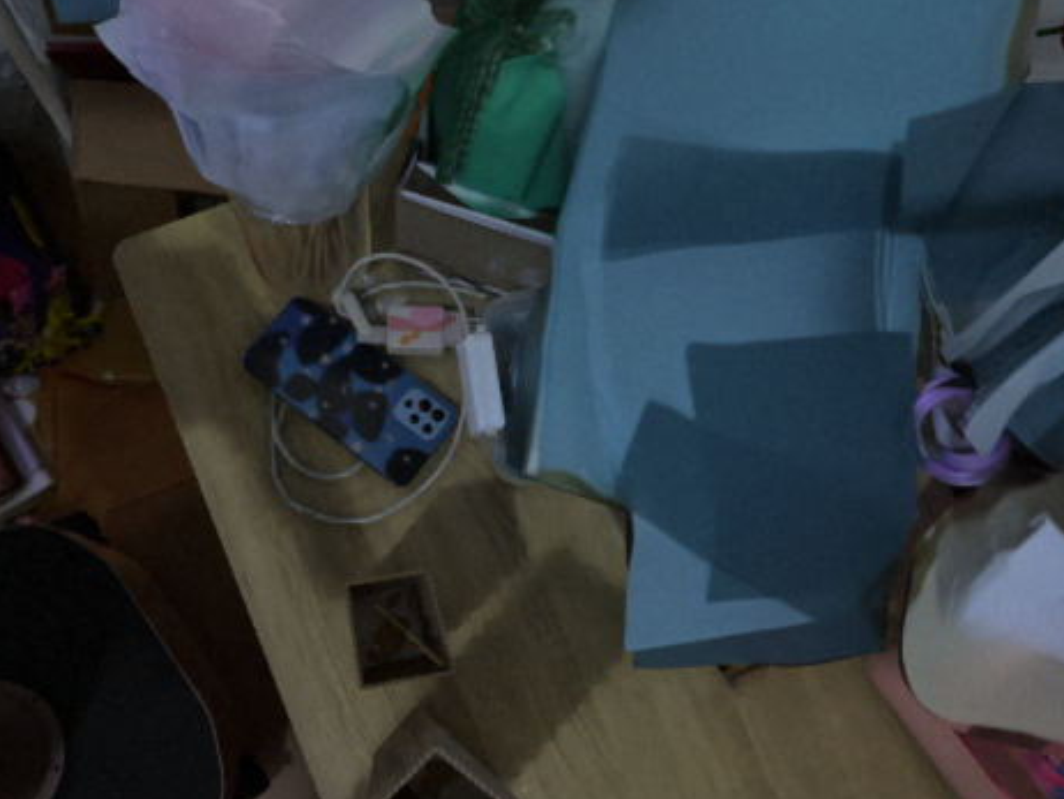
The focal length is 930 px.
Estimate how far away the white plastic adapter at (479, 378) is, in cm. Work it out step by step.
Real size ≈ 6.9 cm
Edges: (472, 334), (487, 430)
Size in the image = sqrt((487 - 472)^2 + (430 - 334)^2) = 97 px
Depth = focal length * real size / size in the image = 930 * 6.9 / 97 = 66.2 cm
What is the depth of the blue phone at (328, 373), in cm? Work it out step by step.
Real size ≈ 17.1 cm
Edges: (267, 326), (432, 453)
Size in the image = sqrt((432 - 267)^2 + (453 - 326)^2) = 208 px
Depth = focal length * real size / size in the image = 930 * 17.1 / 208 = 76.5 cm
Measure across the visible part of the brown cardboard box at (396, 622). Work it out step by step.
Real size ≈ 6.5 cm
Edges: (388, 575), (407, 681)
Size in the image = sqrt((407 - 388)^2 + (681 - 575)^2) = 108 px
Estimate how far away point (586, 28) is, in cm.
67.5
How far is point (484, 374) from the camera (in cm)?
64.7
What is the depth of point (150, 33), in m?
0.483
